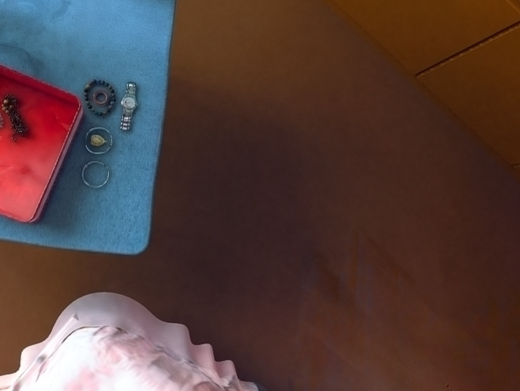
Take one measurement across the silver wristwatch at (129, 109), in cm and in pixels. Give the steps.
Physical size ~ 9.7 cm
Opposite edges: (129, 131), (130, 81)
Size in pixels = sqrt((130 - 129)**2 + (131 - 81)**2) = 50 px
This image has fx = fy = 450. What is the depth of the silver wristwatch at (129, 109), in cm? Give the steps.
Depth = focal length * physical size / size in pixels = 450 * 9.7 / 50 = 87.3 cm
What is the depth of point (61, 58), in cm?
84.7
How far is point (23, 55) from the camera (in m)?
0.834
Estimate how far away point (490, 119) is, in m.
1.451
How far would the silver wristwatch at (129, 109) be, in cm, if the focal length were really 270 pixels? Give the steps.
Depth = focal length * physical size / size in pixels = 270 * 9.7 / 50 = 52.4 cm
